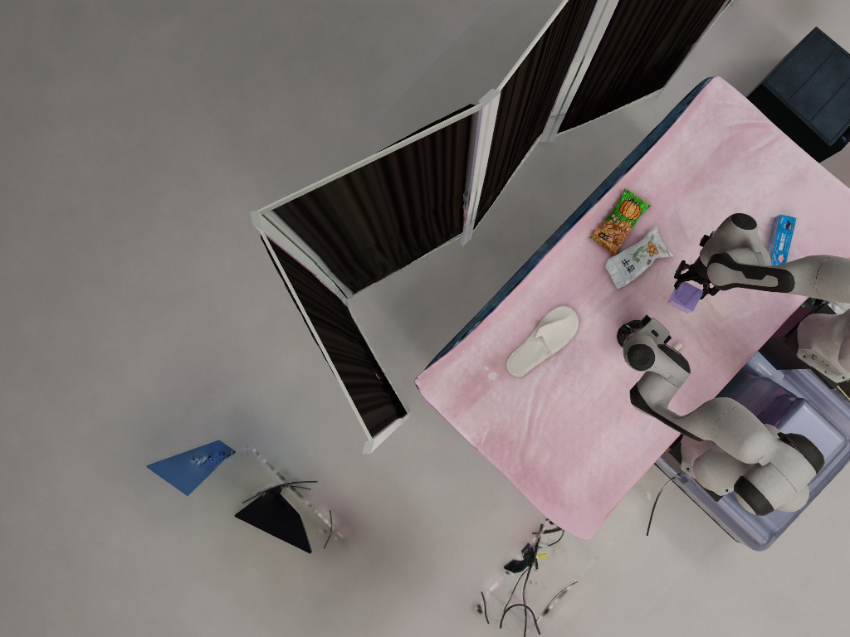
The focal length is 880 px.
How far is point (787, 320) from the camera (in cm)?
288.0
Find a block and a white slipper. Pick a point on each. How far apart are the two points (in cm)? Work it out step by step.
Block: at (691, 294), depth ~ 259.9 cm
White slipper: at (557, 333), depth ~ 273.6 cm
Difference in the image plane ~ 39.0 cm
Depth difference = 273.6 - 259.9 = 13.7 cm
Total distance = sqrt(difference in the image plane**2 + depth difference**2) = sqrt(39.0**2 + 13.7**2) = 41.3 cm
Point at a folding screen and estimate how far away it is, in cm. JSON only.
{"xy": [347, 246], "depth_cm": 253.0}
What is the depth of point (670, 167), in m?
2.79
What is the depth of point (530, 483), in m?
2.73
